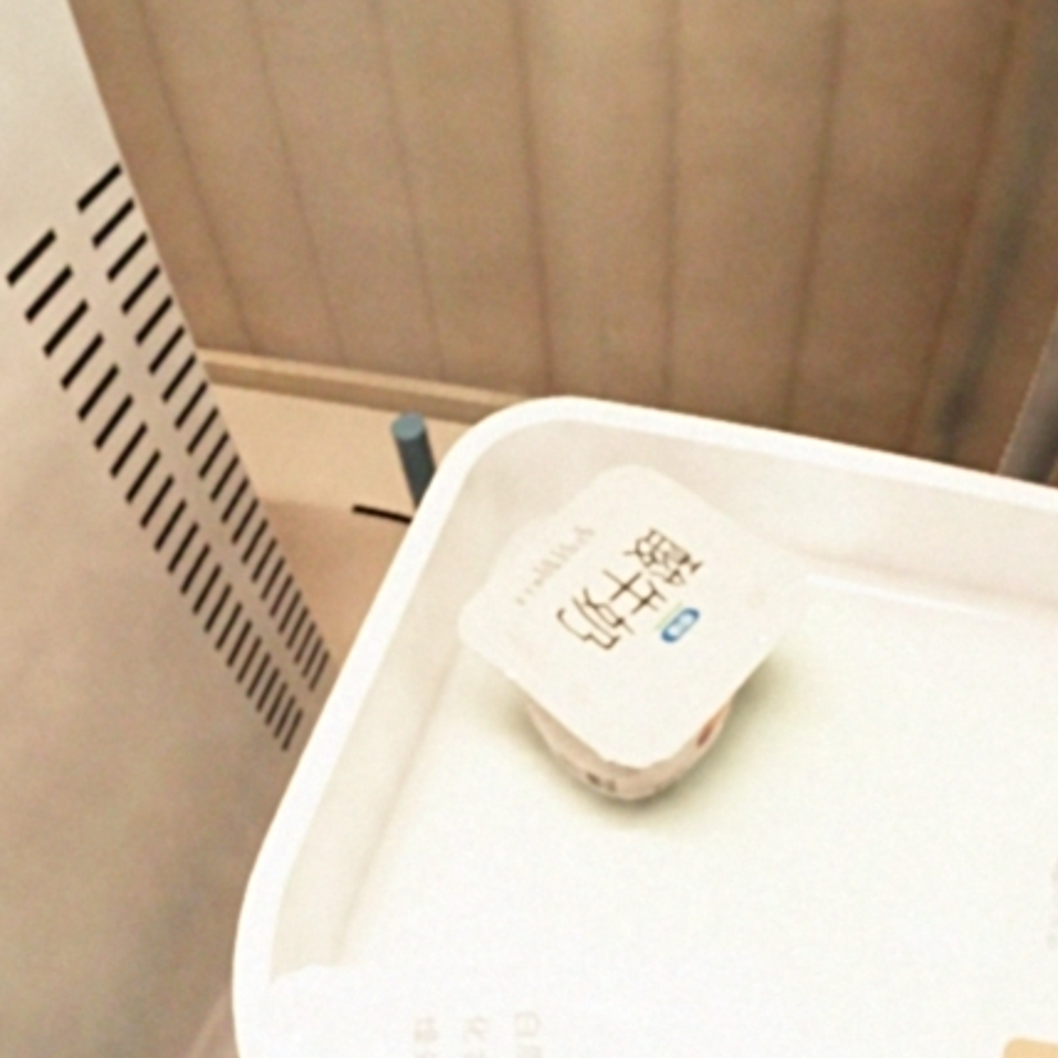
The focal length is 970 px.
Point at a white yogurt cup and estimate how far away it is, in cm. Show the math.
Location: (651, 646)
Edge pixels: (536, 725), (737, 524)
Size in pixels = sqrt((737 - 536)^2 + (725 - 524)^2) = 284 px
Actual size: about 6.9 cm
Depth = focal length * actual size / size in pixels = 970 * 6.9 / 284 = 23.6 cm
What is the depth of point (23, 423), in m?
0.204
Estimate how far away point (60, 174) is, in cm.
19.5
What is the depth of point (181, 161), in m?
0.534
